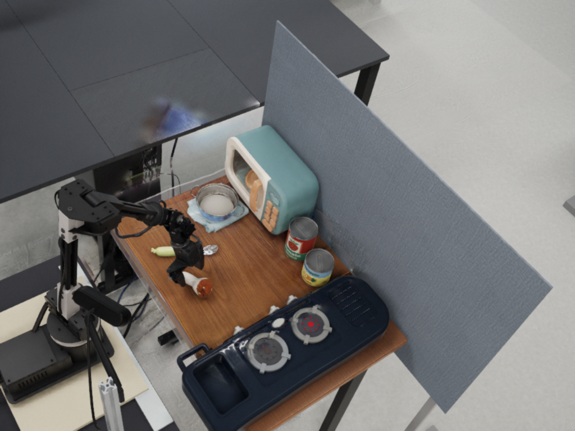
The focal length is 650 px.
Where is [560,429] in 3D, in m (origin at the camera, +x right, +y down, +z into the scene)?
(0.866, 0.679, 2.077)

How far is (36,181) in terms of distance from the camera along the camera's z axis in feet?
4.870

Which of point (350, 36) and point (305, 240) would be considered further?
point (350, 36)

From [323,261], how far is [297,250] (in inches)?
2.55

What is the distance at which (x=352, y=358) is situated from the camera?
1366mm

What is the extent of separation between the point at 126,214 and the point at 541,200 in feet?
6.730

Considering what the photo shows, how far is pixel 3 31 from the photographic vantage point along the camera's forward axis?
1.786 m

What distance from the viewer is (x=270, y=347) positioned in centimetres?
131.1

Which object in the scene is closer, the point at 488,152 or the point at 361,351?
the point at 361,351

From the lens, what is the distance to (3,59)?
5.640 ft

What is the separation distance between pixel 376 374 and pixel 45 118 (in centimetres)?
126.3

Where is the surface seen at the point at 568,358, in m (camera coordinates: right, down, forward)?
(0.965, 0.491, 2.244)

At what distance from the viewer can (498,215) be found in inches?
102.85

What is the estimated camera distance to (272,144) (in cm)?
151.6

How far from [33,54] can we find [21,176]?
43.4 cm

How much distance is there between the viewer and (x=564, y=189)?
2757mm

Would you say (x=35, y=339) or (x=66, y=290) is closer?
(x=66, y=290)
